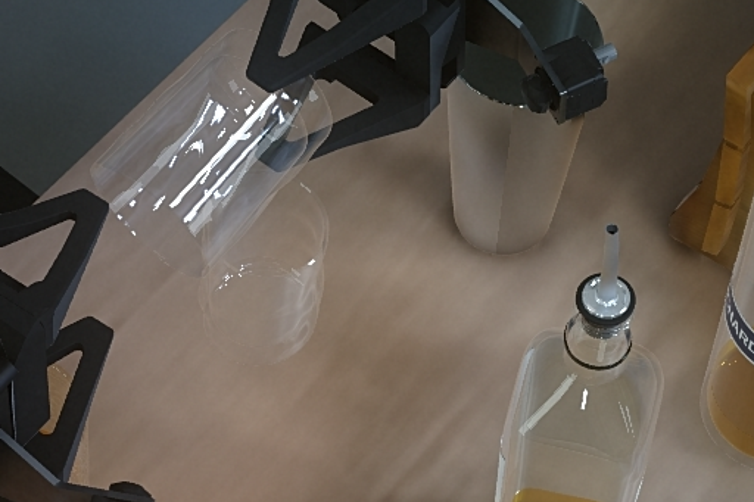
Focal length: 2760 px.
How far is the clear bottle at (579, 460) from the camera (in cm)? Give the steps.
Actual size ~ 6.9 cm
Edge pixels: (500, 440), (643, 476)
Size in the image = sqrt((643 - 500)**2 + (476 - 440)**2) = 147 px
Depth = focal length * actual size / size in the image = 2760 * 6.9 / 147 = 129.6 cm
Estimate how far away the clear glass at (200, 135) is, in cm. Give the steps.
Actual size ~ 6.5 cm
Edge pixels: (159, 96), (270, 201)
Size in the image = sqrt((270 - 159)**2 + (201 - 96)**2) = 153 px
Depth = focal length * actual size / size in the image = 2760 * 6.5 / 153 = 117.3 cm
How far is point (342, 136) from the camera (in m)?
1.224
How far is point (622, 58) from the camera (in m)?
1.621
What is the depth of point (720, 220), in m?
1.497
